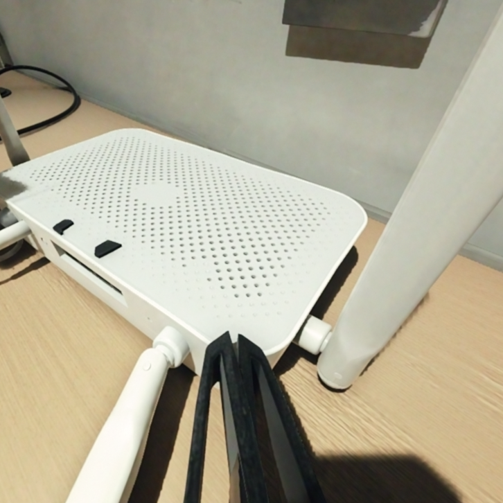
The remaining forward travel before the fingers are even with the white router at pixel column 184, row 215 is 75 mm.
Relative to my fingers, the white router at pixel column 184, row 215 is on my left.
Seen from the gripper's frame, the fingertips reach the point at column 251, row 107 by moving 28 mm right, 56 mm up and 214 mm forward.
Measured at the fingertips, my distance to the point at column 371, row 242 is 147 mm.
